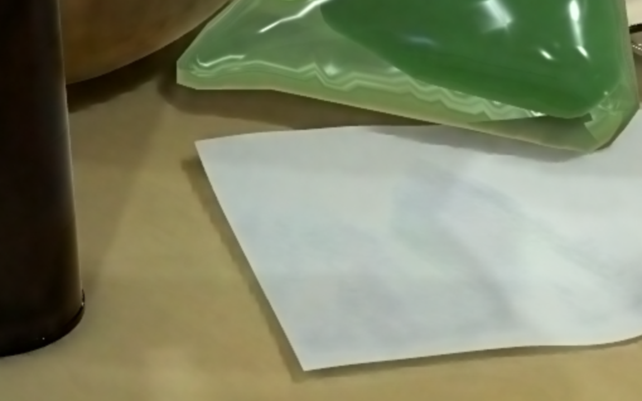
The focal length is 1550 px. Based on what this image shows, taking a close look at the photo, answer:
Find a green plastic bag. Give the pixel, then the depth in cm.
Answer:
[414, 25], 61.4 cm

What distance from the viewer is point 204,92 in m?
0.679

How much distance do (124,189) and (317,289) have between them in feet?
0.352

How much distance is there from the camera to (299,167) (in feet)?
1.982

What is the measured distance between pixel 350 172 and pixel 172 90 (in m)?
0.114

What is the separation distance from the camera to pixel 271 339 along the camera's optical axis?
0.506m

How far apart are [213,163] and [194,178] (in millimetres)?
11

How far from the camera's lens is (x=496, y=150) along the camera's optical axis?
2.051 feet

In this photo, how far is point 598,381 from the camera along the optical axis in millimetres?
485

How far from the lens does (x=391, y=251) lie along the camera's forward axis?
549 mm

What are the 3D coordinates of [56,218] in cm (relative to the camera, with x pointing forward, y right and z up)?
(48.7, -8.2, -0.6)

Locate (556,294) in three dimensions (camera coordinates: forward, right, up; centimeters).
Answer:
(52.7, 8.1, -3.2)

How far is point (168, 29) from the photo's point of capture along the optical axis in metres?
0.648

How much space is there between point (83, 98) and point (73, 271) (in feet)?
0.593

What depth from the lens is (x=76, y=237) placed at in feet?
1.657
